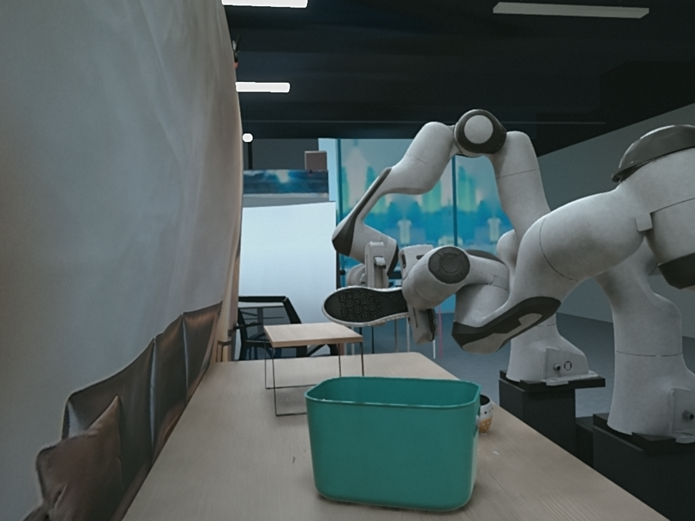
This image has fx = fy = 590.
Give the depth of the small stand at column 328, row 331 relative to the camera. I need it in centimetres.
Close to 140 cm.
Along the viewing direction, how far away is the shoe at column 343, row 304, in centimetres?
I'd estimate 124 cm.
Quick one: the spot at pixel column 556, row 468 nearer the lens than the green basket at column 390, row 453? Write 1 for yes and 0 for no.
0
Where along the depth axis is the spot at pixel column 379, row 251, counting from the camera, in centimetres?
Close to 140 cm.
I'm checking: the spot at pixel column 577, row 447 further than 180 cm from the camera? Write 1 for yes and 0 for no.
0
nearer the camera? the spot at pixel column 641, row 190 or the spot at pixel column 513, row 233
That's the spot at pixel column 641, row 190.
